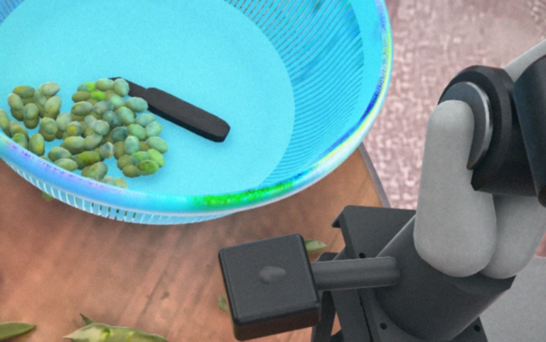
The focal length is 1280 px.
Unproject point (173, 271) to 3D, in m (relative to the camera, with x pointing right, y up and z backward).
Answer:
(-0.059, -0.059, -0.757)

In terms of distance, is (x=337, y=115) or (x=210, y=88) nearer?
(x=337, y=115)

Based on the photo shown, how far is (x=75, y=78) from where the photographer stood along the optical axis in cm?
82.1

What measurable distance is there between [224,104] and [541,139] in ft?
1.12

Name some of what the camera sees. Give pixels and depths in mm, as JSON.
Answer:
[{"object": "small black knife", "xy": [162, 100], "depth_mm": 814}, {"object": "green shelled beans", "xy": [96, 111], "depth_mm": 796}]

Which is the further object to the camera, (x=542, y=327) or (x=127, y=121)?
(x=542, y=327)

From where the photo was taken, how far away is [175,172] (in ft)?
2.61

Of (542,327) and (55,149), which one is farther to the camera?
(542,327)

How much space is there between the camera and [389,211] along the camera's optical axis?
2.205 feet

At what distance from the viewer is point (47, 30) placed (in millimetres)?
838

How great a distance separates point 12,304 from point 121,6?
240mm

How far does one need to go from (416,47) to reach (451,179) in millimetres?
1394

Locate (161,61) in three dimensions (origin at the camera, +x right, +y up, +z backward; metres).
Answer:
(-0.073, 0.072, -0.845)

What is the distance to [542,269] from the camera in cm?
150.4

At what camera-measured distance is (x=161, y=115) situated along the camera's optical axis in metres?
0.81

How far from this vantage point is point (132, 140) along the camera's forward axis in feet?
2.59

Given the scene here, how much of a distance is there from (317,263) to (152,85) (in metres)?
0.27

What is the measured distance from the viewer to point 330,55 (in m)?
0.82
